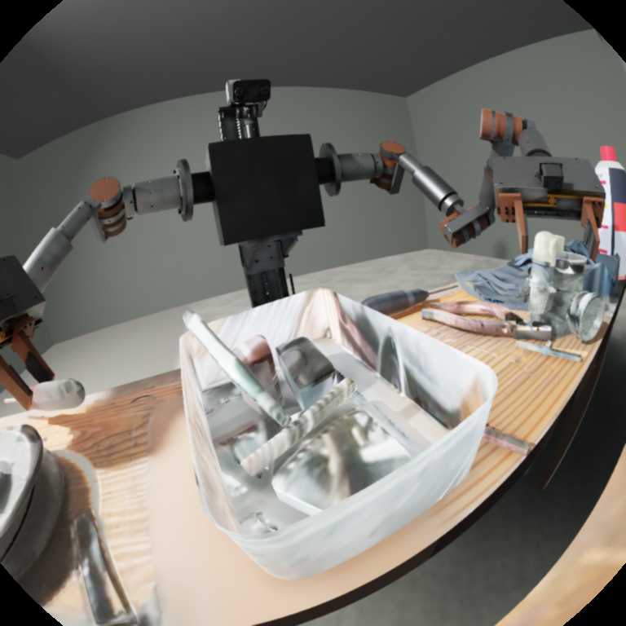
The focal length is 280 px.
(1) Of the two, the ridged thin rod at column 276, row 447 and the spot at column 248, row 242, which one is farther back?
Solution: When the ridged thin rod at column 276, row 447 and the spot at column 248, row 242 are compared by camera distance, the farther is the spot at column 248, row 242.
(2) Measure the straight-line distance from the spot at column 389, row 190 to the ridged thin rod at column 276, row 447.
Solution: The distance of the spot at column 389, row 190 from the ridged thin rod at column 276, row 447 is about 92.5 cm.
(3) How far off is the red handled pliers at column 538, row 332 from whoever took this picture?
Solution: The camera depth at the red handled pliers at column 538, row 332 is 18.6 cm.
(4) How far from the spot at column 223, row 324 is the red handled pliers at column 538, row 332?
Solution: The segment joining the red handled pliers at column 538, row 332 and the spot at column 223, row 324 has a length of 27.6 cm.
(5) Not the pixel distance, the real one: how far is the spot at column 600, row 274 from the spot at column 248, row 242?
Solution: The spot at column 600, row 274 and the spot at column 248, row 242 are 74.0 cm apart.
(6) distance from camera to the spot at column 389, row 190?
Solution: Seen from the camera, the spot at column 389, row 190 lies at a depth of 85.5 cm.
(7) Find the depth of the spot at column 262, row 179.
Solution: The camera sees the spot at column 262, row 179 at a depth of 65.0 cm.
